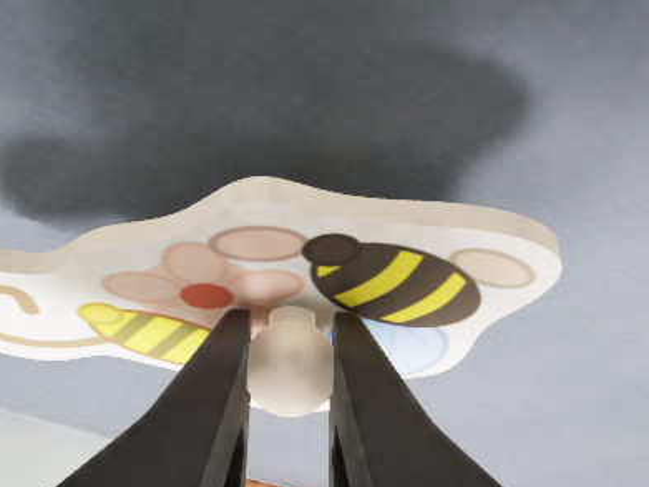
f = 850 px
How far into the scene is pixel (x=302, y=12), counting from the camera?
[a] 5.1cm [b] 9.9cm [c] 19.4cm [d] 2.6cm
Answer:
b
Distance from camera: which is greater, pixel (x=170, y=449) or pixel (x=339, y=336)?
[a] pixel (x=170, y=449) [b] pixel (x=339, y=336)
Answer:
b
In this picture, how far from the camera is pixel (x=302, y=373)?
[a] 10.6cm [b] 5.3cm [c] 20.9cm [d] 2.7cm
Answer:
a
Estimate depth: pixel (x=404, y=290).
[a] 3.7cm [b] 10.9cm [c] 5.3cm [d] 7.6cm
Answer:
b
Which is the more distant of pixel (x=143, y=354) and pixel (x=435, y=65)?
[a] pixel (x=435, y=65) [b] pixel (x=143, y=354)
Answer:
b
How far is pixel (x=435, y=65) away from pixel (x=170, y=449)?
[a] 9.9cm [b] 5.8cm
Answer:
b
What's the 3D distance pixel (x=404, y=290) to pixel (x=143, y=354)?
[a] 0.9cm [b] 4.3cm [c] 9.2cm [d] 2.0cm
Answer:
b
